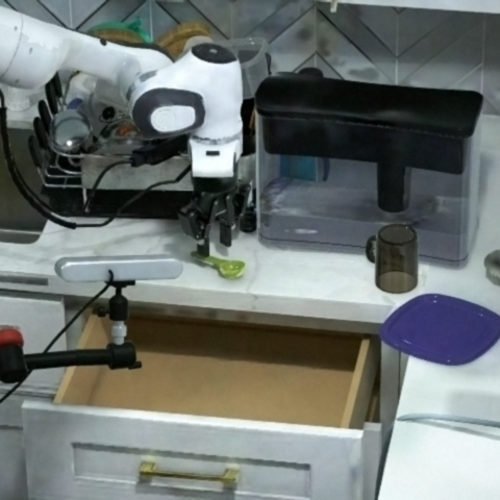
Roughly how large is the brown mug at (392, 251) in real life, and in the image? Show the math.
True size ≈ 10.9 cm
Opposite edges: (392, 224), (392, 293)
Size in pixels = 293 − 224 = 69 px
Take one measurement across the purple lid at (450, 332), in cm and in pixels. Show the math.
True size ≈ 17.0 cm
Opposite edges: (392, 313), (492, 346)
Size in pixels = √((492 − 392)² + (346 − 313)²) = 105 px
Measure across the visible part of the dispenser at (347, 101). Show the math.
True size ≈ 35.6 cm
Opposite edges: (255, 92), (478, 115)
Size in pixels = √((478 − 255)² + (115 − 92)²) = 224 px
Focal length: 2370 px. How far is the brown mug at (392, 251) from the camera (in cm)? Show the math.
Depth = focal length × true size ÷ size in pixels = 2370 × 10.9 ÷ 69 = 374.4 cm
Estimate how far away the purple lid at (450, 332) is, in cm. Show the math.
Depth = focal length × true size ÷ size in pixels = 2370 × 17.0 ÷ 105 = 383.7 cm
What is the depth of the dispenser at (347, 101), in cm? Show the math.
Depth = focal length × true size ÷ size in pixels = 2370 × 35.6 ÷ 224 = 376.7 cm
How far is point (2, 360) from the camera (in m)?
3.19
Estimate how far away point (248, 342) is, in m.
4.00
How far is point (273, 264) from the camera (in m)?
3.81
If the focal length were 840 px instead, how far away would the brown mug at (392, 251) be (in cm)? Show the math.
Depth = focal length × true size ÷ size in pixels = 840 × 10.9 ÷ 69 = 132.7 cm
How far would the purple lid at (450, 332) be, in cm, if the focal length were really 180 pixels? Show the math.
Depth = focal length × true size ÷ size in pixels = 180 × 17.0 ÷ 105 = 29.1 cm
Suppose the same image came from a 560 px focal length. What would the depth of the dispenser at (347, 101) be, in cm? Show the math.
Depth = focal length × true size ÷ size in pixels = 560 × 35.6 ÷ 224 = 89.0 cm
